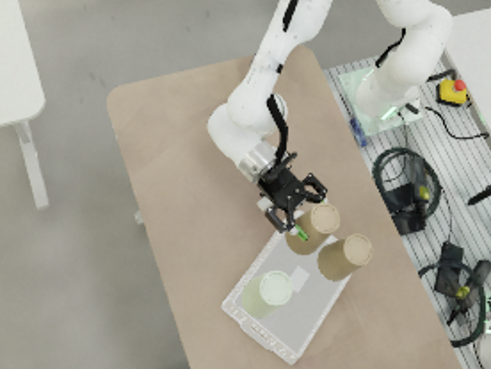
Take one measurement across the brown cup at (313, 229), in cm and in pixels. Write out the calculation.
True size: about 8.0 cm
Edge pixels: (299, 215), (325, 241)
Size in pixels = sqrt((325 - 299)^2 + (241 - 215)^2) = 37 px
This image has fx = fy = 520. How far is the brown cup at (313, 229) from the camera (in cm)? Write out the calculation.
Depth = focal length * true size / size in pixels = 520 * 8.0 / 37 = 112.4 cm
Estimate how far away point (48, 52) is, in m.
2.26
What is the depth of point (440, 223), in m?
1.60
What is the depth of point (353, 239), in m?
1.09
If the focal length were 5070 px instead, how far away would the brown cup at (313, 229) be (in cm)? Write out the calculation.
Depth = focal length * true size / size in pixels = 5070 * 8.0 / 37 = 1096.2 cm
